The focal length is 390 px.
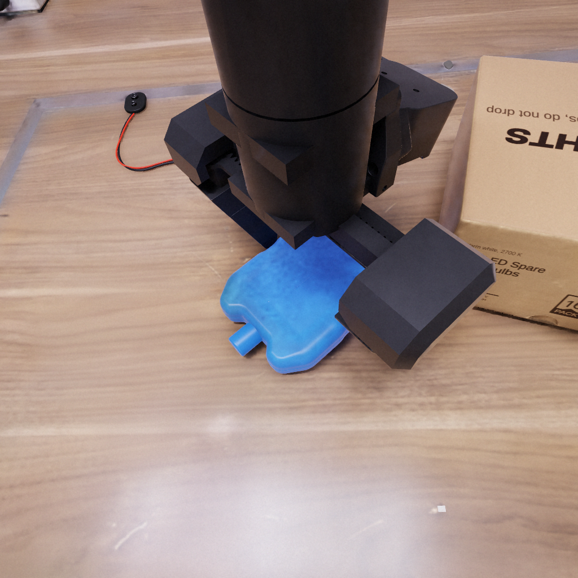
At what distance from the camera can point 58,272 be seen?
0.319 metres

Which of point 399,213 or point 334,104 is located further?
point 399,213

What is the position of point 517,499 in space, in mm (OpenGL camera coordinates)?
(129, -119, -217)

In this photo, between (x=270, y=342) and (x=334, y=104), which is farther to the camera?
(x=270, y=342)

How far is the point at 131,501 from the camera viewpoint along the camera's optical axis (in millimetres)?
233

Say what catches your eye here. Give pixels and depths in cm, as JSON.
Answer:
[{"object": "battery snap", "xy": [136, 102], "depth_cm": 41.2}]

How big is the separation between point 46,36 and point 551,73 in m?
0.580

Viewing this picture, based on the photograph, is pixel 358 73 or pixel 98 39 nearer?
pixel 358 73

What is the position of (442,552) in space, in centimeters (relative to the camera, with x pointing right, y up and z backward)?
(8.3, -14.3, -20.9)

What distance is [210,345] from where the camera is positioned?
0.277m

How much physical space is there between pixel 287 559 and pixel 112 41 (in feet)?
1.896

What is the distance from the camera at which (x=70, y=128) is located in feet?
1.338

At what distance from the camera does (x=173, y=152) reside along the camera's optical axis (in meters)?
0.224

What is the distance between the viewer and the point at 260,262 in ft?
0.904

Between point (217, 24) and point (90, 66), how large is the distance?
0.455 m

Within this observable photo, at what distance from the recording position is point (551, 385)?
245 mm

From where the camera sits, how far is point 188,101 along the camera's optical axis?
0.414 meters
